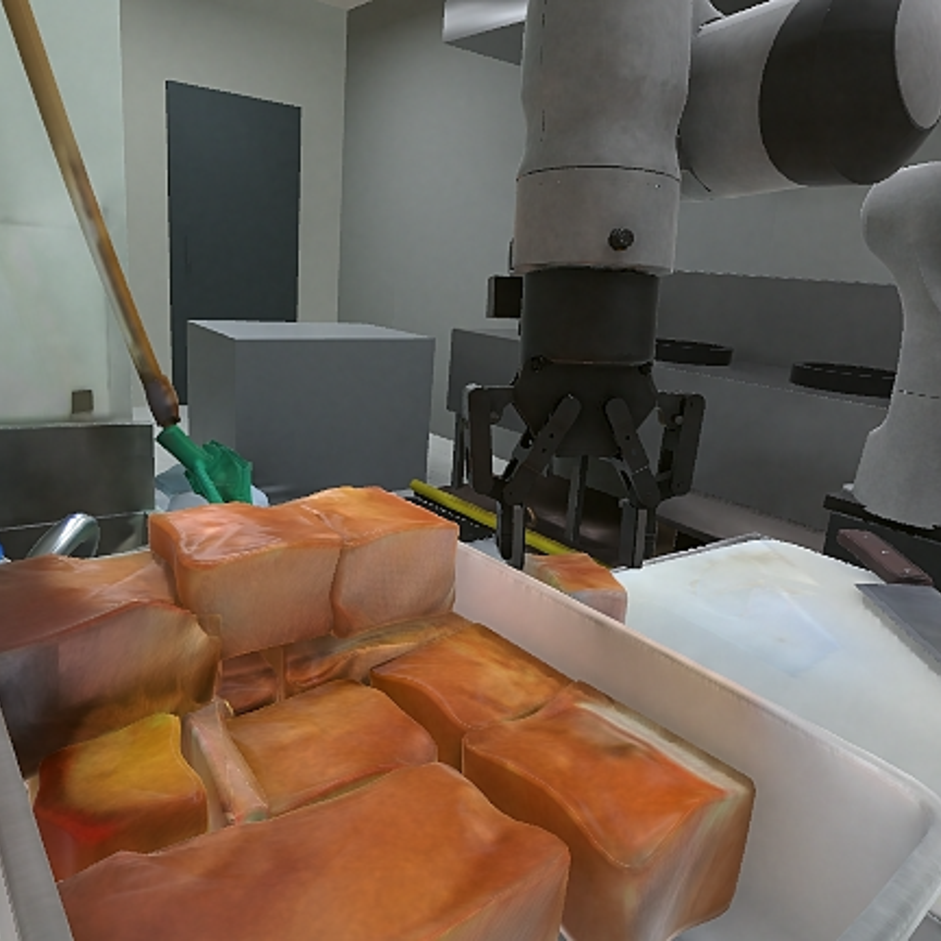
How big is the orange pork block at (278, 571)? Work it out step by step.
Actual span ~ 7.3 cm
Edge pixels: (176, 588), (337, 562)
Span in the image = sqrt((337 - 176)**2 + (588 - 562)**2) = 163 px
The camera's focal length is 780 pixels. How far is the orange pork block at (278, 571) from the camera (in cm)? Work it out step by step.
Distance from the camera = focal length * actual span / span in the image = 780 * 7.3 / 163 = 34.9 cm
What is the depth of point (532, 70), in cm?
39.6
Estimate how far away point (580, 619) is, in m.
0.37
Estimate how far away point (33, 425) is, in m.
1.05
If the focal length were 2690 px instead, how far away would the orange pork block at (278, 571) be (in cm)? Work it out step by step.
Distance from the camera = focal length * actual span / span in the image = 2690 * 7.3 / 163 = 120.5 cm
